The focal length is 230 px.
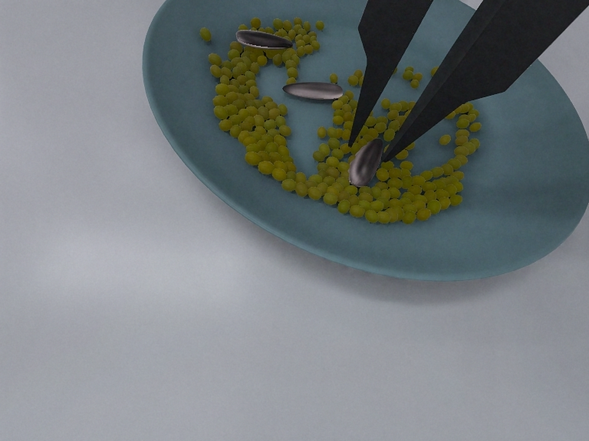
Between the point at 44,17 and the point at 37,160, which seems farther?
the point at 44,17

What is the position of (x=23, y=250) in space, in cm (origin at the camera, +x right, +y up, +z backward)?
(-8.2, -0.9, -6.8)

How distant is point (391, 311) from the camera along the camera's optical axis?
0.252 feet

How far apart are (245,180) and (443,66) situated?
64mm

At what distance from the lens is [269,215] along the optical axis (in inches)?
2.43

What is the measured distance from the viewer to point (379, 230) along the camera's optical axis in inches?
2.91

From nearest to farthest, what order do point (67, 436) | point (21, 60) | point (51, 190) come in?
point (67, 436) → point (51, 190) → point (21, 60)

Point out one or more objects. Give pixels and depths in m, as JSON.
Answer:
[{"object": "sunflower seed", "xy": [364, 158], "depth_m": 0.089}]

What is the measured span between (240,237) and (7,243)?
69 mm

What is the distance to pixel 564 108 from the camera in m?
0.103

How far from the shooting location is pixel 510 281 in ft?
0.288

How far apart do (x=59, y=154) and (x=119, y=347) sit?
7.3 cm

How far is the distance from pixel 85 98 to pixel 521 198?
179 mm

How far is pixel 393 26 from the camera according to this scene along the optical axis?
0.167ft

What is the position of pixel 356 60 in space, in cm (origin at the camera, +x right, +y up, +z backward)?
(3.4, 8.8, -12.4)

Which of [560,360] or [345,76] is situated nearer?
[560,360]

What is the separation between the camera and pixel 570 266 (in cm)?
9.5

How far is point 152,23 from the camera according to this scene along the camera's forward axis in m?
0.084
